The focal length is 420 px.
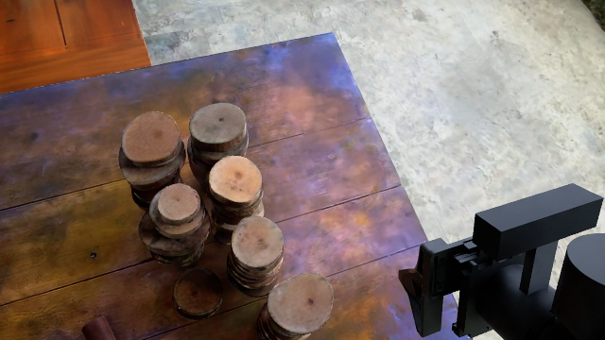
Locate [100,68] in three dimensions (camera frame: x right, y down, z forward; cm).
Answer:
(-53.3, -26.8, 110.5)

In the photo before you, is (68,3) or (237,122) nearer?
(237,122)

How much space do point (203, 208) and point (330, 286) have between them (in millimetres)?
178

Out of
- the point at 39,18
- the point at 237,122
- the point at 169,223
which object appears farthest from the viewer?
the point at 39,18

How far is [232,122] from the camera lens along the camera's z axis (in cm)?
53.2

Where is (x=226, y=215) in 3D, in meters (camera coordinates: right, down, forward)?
(-0.097, 0.059, 0.536)

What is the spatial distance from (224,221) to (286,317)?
17.3cm

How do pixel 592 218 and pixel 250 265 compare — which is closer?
pixel 592 218

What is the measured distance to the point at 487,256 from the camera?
0.339m

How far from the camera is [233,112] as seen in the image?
1.763ft

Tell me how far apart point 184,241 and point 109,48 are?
828mm

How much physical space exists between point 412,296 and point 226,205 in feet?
0.771

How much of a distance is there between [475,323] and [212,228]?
1.241 ft

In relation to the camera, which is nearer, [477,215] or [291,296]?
[477,215]

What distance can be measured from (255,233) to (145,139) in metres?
0.181

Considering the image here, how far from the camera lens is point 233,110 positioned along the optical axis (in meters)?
0.538

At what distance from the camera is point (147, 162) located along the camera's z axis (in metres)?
0.509

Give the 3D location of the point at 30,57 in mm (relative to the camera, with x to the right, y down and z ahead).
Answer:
(-708, -294, 1090)

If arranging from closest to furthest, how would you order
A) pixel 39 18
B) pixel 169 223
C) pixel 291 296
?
pixel 291 296 → pixel 169 223 → pixel 39 18

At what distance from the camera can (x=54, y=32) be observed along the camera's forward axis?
3.714ft

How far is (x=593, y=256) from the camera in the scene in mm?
253

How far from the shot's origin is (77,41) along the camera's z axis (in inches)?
44.50

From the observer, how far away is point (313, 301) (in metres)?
0.458
